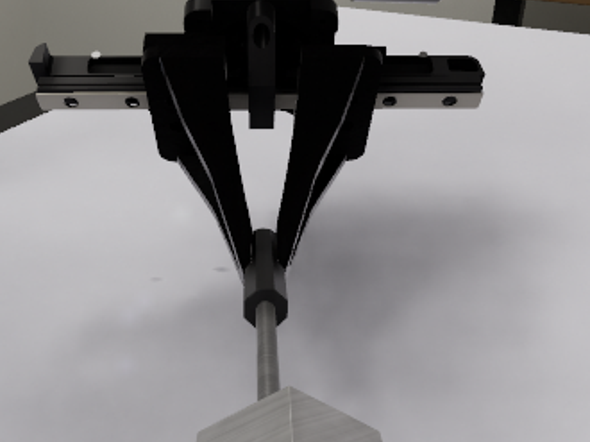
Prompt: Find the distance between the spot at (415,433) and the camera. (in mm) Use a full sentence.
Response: The camera is separated from the spot at (415,433) by 224 millimeters.

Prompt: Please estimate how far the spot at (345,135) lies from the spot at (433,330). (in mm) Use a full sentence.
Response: In the real scene, the spot at (345,135) and the spot at (433,330) are separated by 84 millimeters, point to point.

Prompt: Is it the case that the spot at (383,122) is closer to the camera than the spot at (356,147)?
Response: No.

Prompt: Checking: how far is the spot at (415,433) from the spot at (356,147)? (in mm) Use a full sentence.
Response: The distance from the spot at (415,433) to the spot at (356,147) is 119 millimeters.

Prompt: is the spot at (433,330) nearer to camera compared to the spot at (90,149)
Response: Yes.

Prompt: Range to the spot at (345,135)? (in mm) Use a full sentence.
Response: In camera coordinates, the spot at (345,135) has a depth of 282 millimeters.

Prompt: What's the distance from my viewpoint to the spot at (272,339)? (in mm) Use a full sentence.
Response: From where the picture was taken, the spot at (272,339) is about 183 millimeters away.

